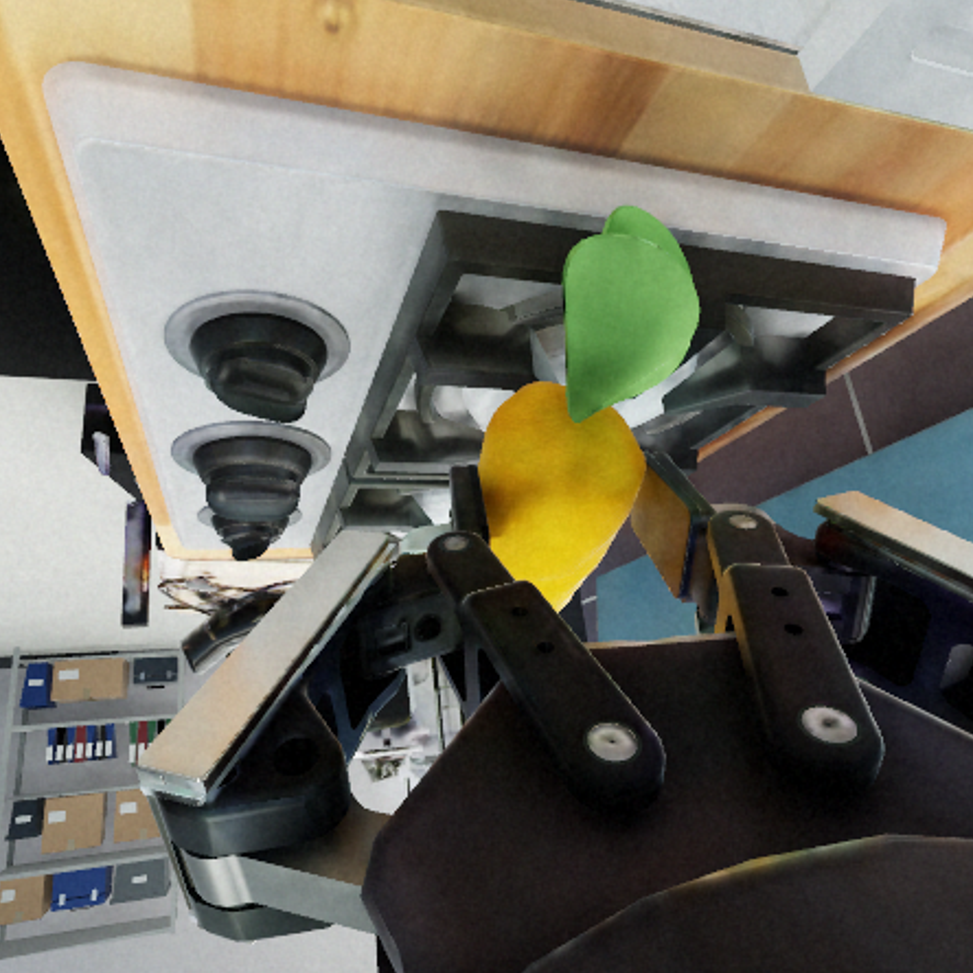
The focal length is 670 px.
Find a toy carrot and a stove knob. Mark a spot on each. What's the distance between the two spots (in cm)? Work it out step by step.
Toy carrot: at (614, 285), depth ≈ 12.2 cm
Stove knob: at (233, 476), depth ≈ 24.1 cm
Offset in the image plane ≈ 11.1 cm
Depth offset = 24.1 − 12.2 = 11.9 cm
Distance = √(offset in the image plane² + depth offset²) = √(11.1² + 11.9²) = 16.3 cm
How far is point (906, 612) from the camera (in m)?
0.120
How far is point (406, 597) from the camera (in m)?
0.122
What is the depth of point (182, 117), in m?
0.125
